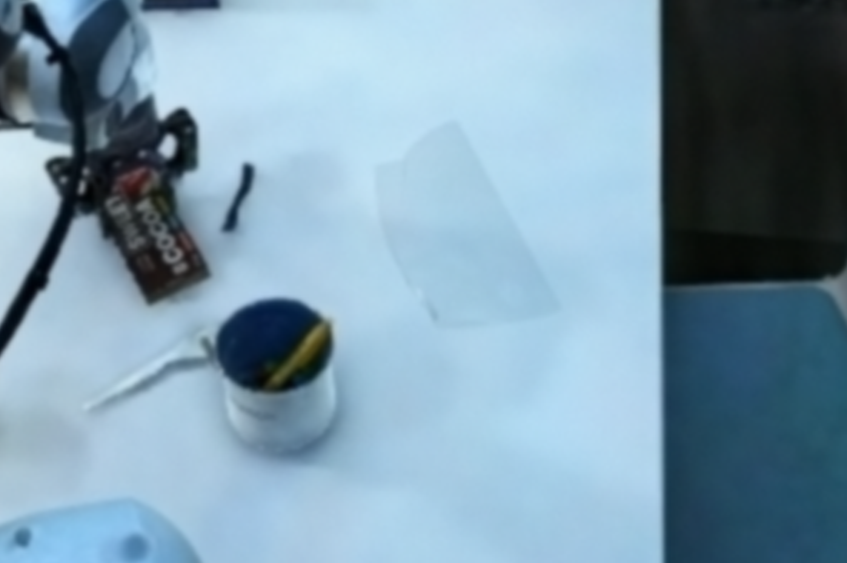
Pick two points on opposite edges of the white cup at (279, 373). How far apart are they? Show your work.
True size ≈ 12.4 cm
Edge pixels: (251, 303), (307, 442)
Size in pixels = √((307 − 251)² + (442 − 303)²) = 150 px
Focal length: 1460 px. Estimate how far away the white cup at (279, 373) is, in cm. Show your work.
Distance = focal length × true size ÷ size in pixels = 1460 × 12.4 ÷ 150 = 120.7 cm
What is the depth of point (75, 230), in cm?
140.1
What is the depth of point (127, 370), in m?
1.28
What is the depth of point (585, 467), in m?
1.19
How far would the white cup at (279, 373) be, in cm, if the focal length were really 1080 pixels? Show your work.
Distance = focal length × true size ÷ size in pixels = 1080 × 12.4 ÷ 150 = 89.3 cm
